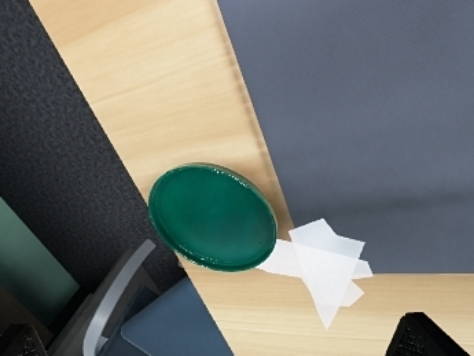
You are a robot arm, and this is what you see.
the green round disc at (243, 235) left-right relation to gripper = right
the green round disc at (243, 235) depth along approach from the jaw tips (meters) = 0.124
